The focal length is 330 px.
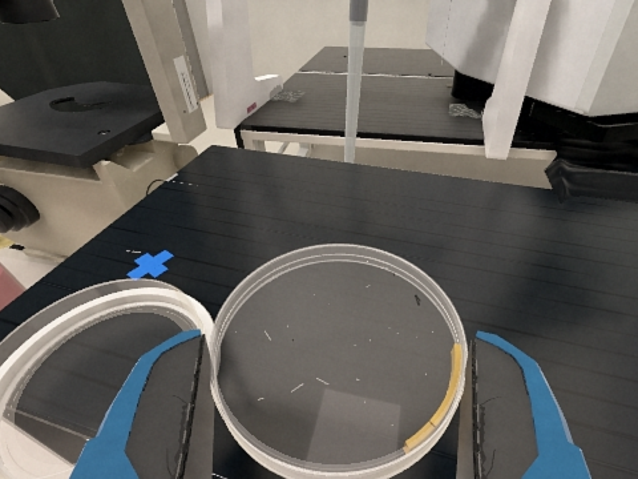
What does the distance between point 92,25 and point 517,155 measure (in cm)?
82.1

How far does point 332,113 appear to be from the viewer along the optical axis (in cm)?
38.2

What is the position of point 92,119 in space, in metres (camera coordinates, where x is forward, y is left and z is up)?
(0.350, 0.224, 0.120)

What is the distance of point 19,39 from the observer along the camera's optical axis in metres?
0.597

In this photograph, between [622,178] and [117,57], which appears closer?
[622,178]

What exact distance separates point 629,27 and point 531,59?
0.058 meters

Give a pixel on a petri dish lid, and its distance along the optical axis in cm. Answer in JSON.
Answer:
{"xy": [315, 339], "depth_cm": 11.6}

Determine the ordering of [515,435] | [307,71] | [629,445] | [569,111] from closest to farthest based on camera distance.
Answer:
[515,435] < [629,445] < [569,111] < [307,71]

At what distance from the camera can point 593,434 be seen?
12.3cm

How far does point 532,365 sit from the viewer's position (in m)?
0.089

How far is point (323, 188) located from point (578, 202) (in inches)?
7.42

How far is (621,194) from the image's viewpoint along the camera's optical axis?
0.231 m

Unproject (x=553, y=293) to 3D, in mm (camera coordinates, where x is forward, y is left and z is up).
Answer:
(173, -128, -29)

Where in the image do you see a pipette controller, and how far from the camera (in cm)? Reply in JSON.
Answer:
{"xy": [354, 89], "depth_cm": 29.4}

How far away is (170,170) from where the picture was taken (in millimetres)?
380

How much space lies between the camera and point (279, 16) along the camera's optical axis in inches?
30.03

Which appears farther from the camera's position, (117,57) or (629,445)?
(117,57)

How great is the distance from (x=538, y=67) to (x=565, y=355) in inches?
9.87

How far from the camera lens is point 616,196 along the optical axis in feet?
0.758
